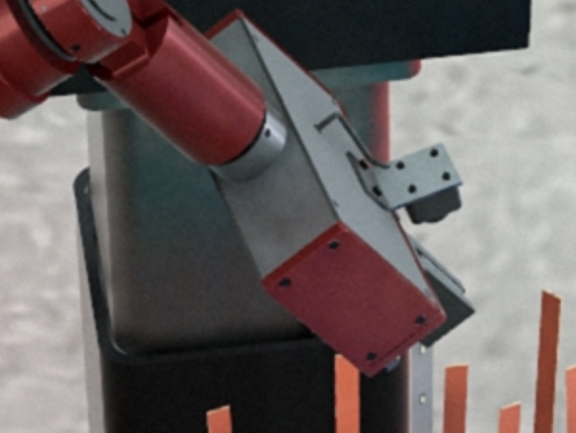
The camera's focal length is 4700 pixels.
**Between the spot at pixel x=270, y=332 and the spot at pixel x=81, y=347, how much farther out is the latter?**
Roughly 4 feet farther from the camera.

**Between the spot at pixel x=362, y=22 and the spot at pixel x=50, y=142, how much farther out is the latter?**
Roughly 5 feet farther from the camera.

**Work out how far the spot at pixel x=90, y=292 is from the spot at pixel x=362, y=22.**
I'd say 1 foot.

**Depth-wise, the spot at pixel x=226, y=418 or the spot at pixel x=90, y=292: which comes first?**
The spot at pixel x=226, y=418 is in front.

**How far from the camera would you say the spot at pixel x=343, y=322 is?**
7 feet.

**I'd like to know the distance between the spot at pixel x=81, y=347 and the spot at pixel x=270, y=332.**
It's about 4 feet.

